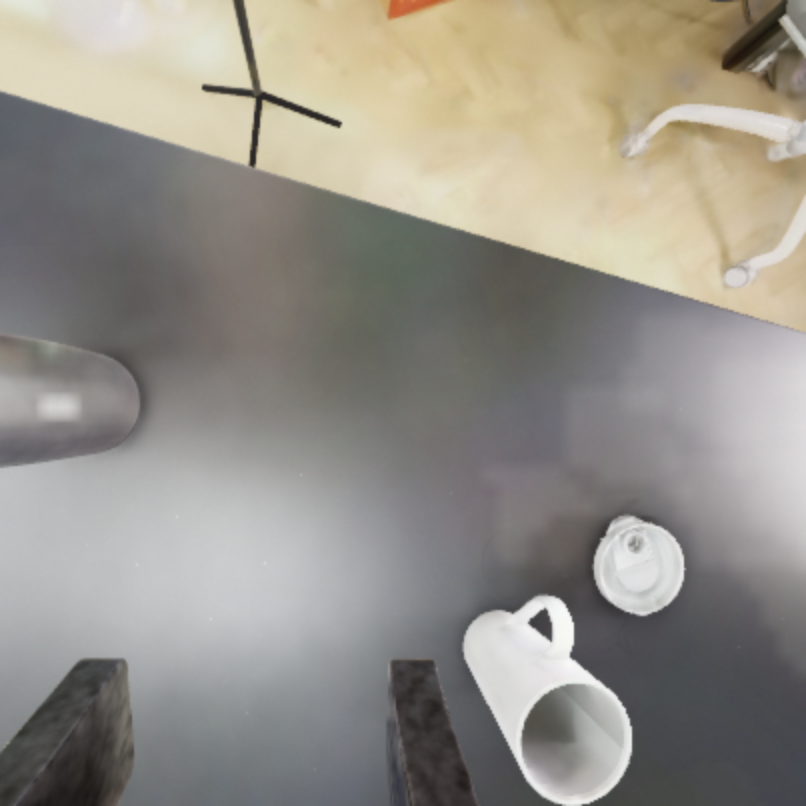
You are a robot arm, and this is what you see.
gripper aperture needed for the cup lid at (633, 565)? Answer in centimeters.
9.0 centimeters
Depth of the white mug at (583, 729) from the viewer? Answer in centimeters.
34.2 centimeters
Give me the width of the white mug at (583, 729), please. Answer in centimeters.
8.0 centimeters
